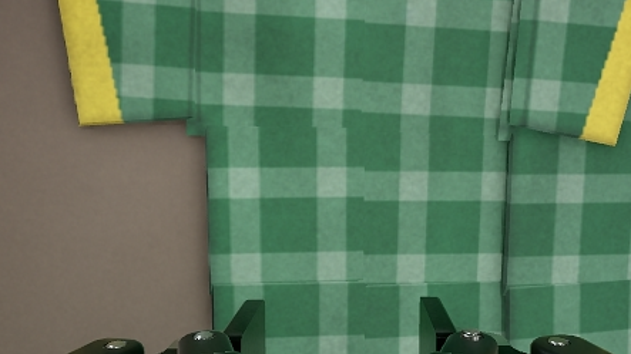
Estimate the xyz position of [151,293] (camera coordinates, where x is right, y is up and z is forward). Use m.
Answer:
(-0.076, -0.055, 0.275)

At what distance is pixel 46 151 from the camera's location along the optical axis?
0.870ft

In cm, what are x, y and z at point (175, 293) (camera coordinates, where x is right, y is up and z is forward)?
(-6.5, -5.5, 27.6)

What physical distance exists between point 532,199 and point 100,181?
0.200m

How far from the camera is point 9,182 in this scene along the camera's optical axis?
266 millimetres

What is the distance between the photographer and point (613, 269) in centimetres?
27.6

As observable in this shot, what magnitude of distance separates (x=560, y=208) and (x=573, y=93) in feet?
0.181

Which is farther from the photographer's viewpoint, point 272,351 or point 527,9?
point 272,351

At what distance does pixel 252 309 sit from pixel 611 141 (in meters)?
0.192

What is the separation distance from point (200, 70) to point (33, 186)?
3.59 inches

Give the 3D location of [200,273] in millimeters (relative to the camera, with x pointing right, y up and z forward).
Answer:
(-54, -46, 275)

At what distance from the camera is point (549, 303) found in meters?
0.276

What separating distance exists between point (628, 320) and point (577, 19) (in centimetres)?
15.2

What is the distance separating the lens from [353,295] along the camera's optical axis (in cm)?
27.5

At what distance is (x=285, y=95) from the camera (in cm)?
26.2

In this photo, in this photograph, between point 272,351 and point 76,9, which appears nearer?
point 76,9

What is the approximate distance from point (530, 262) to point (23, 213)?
23.6 centimetres

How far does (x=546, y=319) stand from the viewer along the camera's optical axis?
277 millimetres

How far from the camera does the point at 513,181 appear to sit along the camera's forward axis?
267mm

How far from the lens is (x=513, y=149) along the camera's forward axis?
26.5 cm
